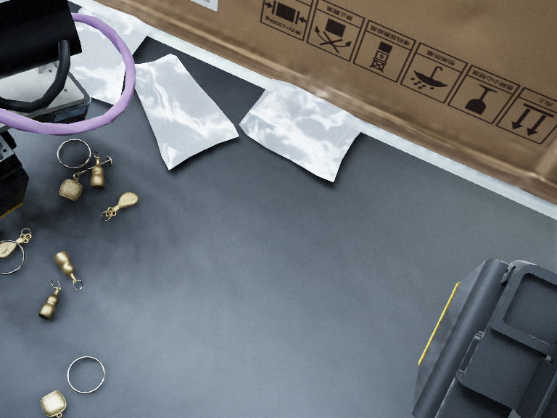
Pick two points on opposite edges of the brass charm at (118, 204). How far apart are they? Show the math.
Actual size ≈ 3.4 cm
Opposite edges: (100, 216), (136, 194)
Size in pixels = √((136 - 100)² + (216 - 194)²) = 42 px
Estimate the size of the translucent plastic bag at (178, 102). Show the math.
Actual size ≈ 8.9 cm
Opposite edges: (158, 59), (202, 150)
Size in pixels = √((202 - 158)² + (150 - 59)²) = 101 px
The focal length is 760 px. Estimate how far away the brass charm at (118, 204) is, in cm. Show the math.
Distance = focal length · actual size / size in pixels = 760 · 3.4 / 42 = 61.5 cm
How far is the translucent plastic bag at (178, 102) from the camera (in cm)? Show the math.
Distance = focal length · actual size / size in pixels = 760 · 8.9 / 101 = 67.0 cm
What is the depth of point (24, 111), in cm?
46.4
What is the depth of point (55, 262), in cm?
60.5
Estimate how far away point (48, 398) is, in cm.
55.9
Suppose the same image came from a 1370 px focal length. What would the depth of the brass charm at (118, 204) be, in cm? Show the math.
Distance = focal length · actual size / size in pixels = 1370 · 3.4 / 42 = 110.9 cm
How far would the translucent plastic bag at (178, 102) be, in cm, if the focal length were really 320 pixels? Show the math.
Distance = focal length · actual size / size in pixels = 320 · 8.9 / 101 = 28.2 cm
